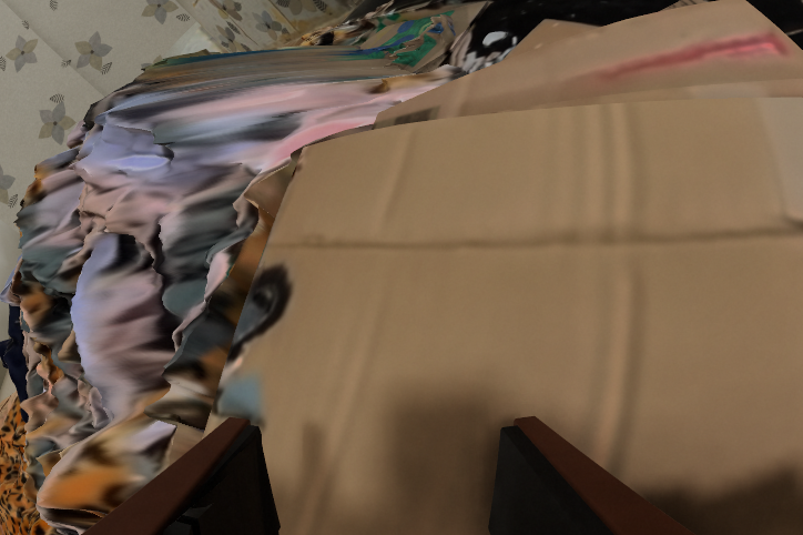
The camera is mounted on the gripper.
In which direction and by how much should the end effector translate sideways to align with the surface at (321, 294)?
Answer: 1.9 cm to the left
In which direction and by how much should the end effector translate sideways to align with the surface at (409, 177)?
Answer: 1.0 cm to the right
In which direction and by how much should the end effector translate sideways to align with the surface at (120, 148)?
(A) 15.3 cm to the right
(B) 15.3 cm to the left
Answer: B
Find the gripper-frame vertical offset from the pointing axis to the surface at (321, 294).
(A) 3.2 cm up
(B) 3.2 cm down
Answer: A
